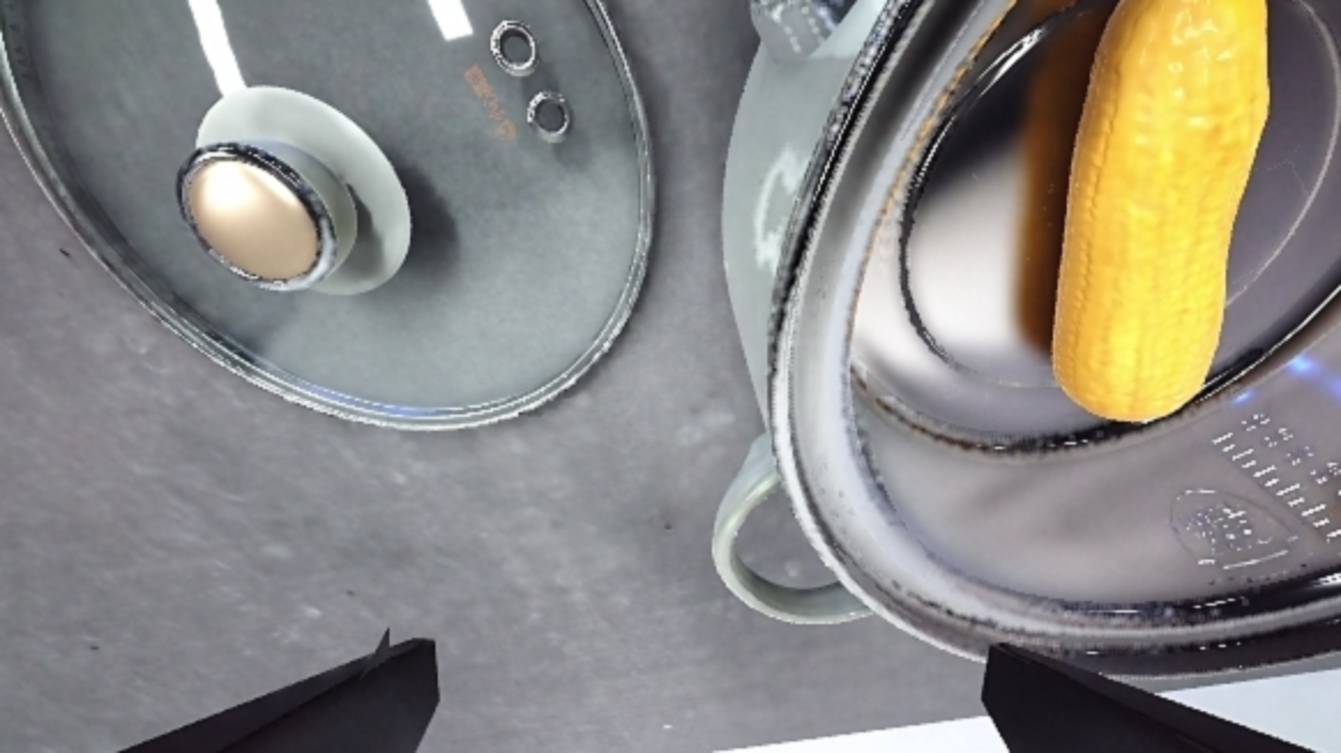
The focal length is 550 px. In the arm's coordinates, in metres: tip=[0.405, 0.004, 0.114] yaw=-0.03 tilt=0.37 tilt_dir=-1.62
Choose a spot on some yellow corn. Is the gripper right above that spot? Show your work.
Yellow corn: at (1185, 79)
Going straight down, the gripper lands at: (704, 235)
Error right in the image: about 0.112 m
Error up in the image: about 0.061 m
Image right, in the arm's axes = (cos(yaw), sin(yaw)) = (cos(-0.03), sin(-0.03)) = (1.000, -0.030)
Image up, in the arm's axes = (-sin(yaw), cos(yaw)) = (0.030, 1.000)
Move = error right * image right + error up * image up = 0.112 * (1.000, -0.030) + 0.061 * (0.030, 1.000) = (0.114, 0.058) m
New position = tip + move = (0.405, 0.004) + (0.114, 0.058) = (0.519, 0.062) m
Distance to move = sqrt(0.114^2 + 0.058^2) = 0.128 m
Lined up (within 0.02 m)? 0.128 >= 0.02, so no
